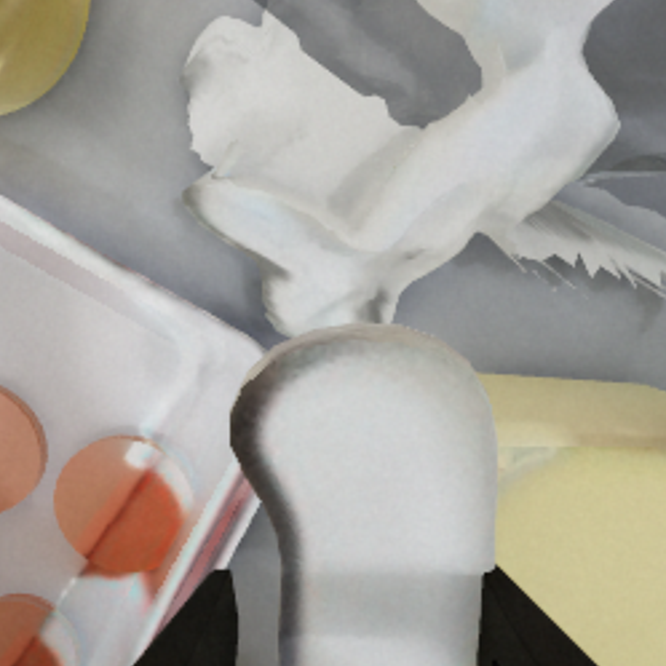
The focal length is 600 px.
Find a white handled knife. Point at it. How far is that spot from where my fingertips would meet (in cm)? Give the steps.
Where the fingertips would meet: pixel (353, 591), depth ≈ 10.4 cm
White handled knife: pixel (391, 584), depth ≈ 9.6 cm
Ahead = object depth − fingertip depth = 9.6 − 10.4 = -0.8 cm
Right of the fingertips ≈ 0.6 cm
Down from the fingertips ≈ -0.4 cm
Distance = √(ahead² + right² + down²) = √((-0.8)² + 0.6² + (-0.4)²) = 1.1 cm
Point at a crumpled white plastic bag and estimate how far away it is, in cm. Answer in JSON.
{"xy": [252, 113], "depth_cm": 18.9}
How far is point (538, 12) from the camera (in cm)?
13.9
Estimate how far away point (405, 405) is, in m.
0.084
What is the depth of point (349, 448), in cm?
8.7
